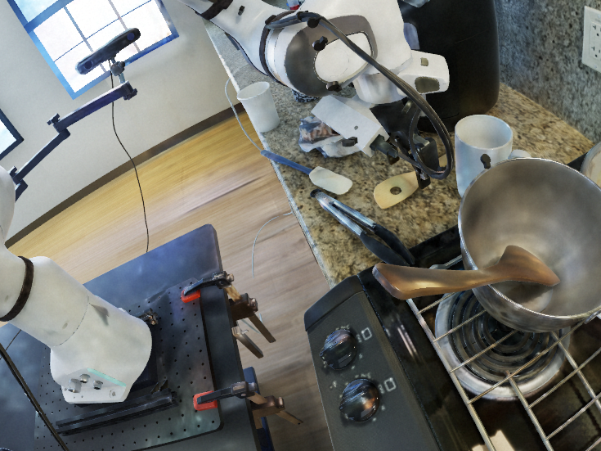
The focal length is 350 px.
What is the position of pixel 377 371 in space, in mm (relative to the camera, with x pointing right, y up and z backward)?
(97, -178, -398)

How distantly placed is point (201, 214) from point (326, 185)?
165.4 cm

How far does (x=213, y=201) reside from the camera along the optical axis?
86.81 inches

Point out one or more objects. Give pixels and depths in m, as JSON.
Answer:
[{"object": "white cup", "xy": [264, 111], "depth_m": 0.822}, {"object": "range knob", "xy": [359, 408], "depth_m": 0.377}, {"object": "light wooden spatula", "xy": [384, 196], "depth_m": 0.594}, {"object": "stove control knob", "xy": [335, 349], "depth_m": 0.431}, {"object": "wire rack", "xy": [531, 415], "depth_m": 0.282}]

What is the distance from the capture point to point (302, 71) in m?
0.337

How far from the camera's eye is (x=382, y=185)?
61.0cm

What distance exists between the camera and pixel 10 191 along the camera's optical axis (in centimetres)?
35.2

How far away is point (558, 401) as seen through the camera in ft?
0.947

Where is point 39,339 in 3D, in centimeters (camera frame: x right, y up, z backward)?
(-35.9, -15.7, -37.0)

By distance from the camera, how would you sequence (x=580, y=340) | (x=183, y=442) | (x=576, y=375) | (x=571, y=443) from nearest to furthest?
(x=571, y=443), (x=576, y=375), (x=580, y=340), (x=183, y=442)

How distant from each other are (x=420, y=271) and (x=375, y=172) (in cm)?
45.5

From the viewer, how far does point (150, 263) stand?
0.739 m

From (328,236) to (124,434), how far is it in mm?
486

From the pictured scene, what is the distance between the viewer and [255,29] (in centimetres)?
38.9

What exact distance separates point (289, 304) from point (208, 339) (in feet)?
3.245

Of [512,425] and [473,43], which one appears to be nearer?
[512,425]

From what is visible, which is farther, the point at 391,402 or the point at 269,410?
the point at 269,410

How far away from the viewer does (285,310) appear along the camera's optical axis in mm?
1514
